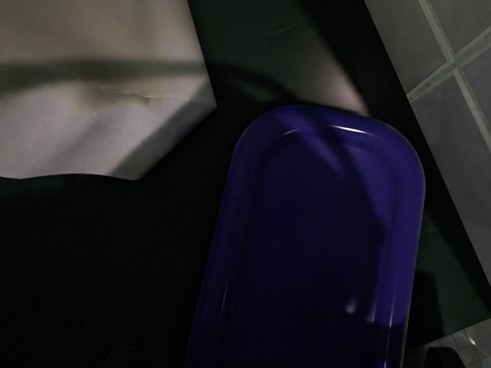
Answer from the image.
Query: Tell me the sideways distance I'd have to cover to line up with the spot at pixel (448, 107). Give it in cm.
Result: right by 5.7 centimetres
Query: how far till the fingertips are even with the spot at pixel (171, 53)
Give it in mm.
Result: 26 millimetres
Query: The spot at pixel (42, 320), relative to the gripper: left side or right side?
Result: left
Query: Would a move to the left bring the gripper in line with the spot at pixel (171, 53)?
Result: yes
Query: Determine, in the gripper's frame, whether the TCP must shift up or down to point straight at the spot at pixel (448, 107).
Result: up
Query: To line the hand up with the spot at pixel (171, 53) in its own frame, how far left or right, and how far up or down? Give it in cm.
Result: left by 3.8 centimetres, up by 9.2 centimetres
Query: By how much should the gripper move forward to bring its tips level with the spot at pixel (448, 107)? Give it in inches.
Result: 0.9 inches
